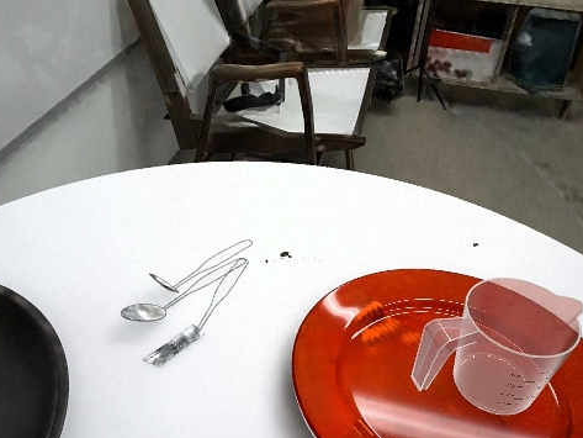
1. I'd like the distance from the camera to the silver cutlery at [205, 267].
61.1 centimetres or so.
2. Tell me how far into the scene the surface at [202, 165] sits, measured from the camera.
77.6 centimetres from the camera.
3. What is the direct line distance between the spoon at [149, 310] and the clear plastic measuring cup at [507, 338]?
Roughly 32.1 centimetres in a straight line.
